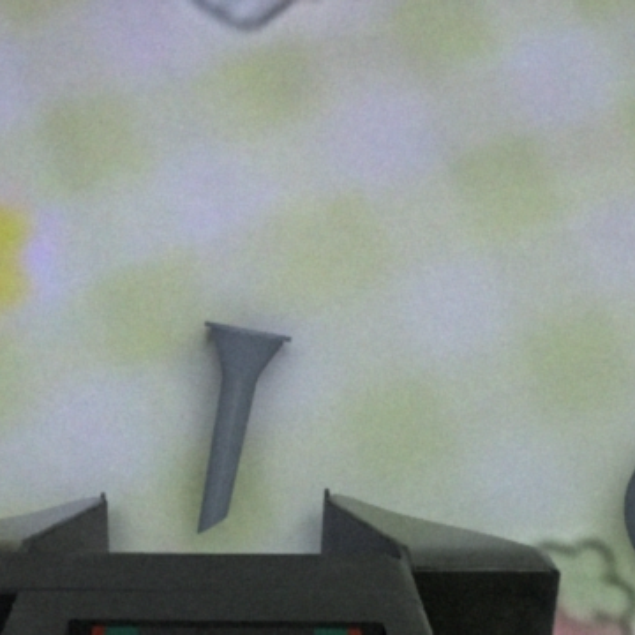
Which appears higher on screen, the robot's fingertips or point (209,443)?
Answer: Point (209,443).
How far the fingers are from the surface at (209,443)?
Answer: 33 millimeters.
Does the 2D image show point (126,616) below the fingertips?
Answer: Yes.
